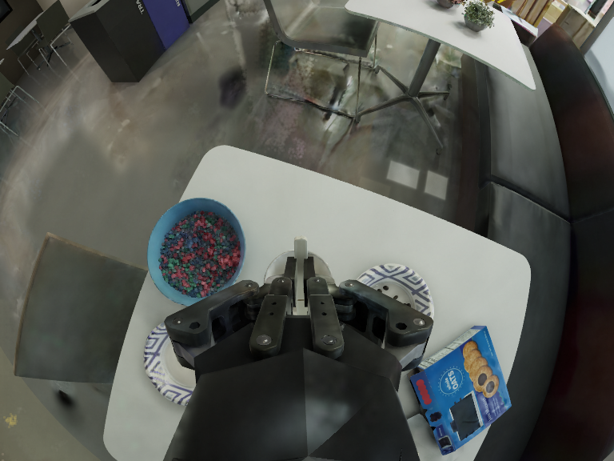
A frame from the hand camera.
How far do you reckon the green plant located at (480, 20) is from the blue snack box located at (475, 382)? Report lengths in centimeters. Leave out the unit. 114.2
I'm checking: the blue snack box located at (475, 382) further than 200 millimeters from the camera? yes
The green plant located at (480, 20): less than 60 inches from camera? yes
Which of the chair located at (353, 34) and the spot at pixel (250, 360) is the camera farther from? chair located at (353, 34)
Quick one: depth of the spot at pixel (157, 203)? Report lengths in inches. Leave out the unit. 51.0
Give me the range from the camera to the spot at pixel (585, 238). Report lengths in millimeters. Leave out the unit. 628
